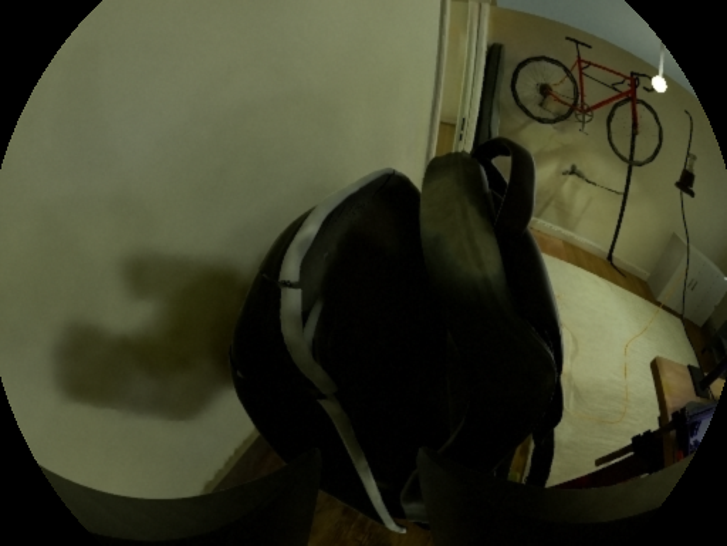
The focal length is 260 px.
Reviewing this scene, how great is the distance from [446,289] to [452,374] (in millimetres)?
104

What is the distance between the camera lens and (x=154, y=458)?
0.567ft

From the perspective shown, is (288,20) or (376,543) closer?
(288,20)

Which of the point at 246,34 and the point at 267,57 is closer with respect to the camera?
the point at 246,34

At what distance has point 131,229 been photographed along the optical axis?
0.130 m

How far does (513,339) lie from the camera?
7.6 cm

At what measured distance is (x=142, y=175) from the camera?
0.124 metres

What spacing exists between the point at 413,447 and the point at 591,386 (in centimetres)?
160.6

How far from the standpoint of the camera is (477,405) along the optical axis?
73mm

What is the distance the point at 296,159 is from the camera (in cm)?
26.3

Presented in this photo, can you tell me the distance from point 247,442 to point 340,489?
1.064ft

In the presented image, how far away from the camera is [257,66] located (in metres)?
0.164

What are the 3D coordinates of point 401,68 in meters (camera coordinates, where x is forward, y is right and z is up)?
(0.380, 0.071, 0.382)

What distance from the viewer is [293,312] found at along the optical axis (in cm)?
9.4

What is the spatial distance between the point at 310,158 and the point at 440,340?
408mm

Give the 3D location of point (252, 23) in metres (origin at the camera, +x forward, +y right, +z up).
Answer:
(0.132, -0.094, 0.210)

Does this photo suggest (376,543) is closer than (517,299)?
No
